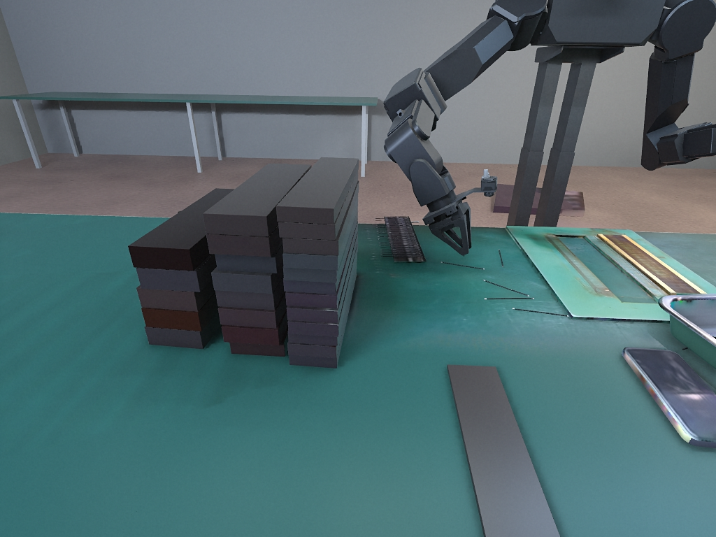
### Give the depth of the dark rectangular block at (317,191) relative to the camera.
1) 19.1 inches 2) 49.3 inches 3) 30.7 inches
1)

### What's the z-distance of the spot at (204,335) from the camera?
1) 10.4 inches 2) 7.1 inches 3) 22.0 inches 4) 15.1 inches
3)

### What's the range from the camera to the dark phone at (666,371)?
1) 11.5 inches 2) 20.3 inches
2)

### Okay, the dark board at (487,404) versus the green jig at (557,264): which one's closer to the camera?
1) the green jig 2) the dark board
2)

